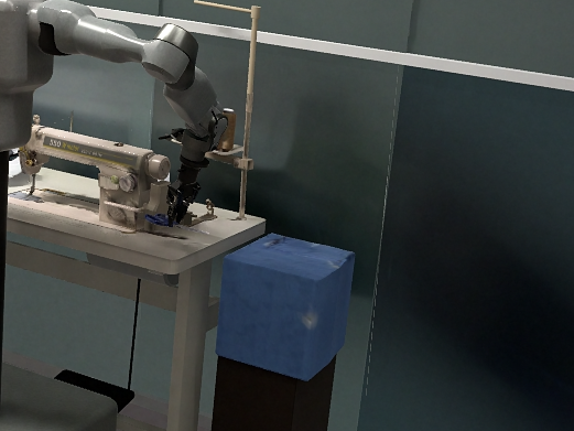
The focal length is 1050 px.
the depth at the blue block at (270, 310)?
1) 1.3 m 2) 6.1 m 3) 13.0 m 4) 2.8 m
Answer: 4
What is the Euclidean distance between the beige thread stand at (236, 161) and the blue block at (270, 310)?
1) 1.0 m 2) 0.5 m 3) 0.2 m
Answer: 2
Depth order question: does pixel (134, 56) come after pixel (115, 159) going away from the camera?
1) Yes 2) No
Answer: 2
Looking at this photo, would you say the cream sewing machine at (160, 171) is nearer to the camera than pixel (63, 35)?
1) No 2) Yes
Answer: 1
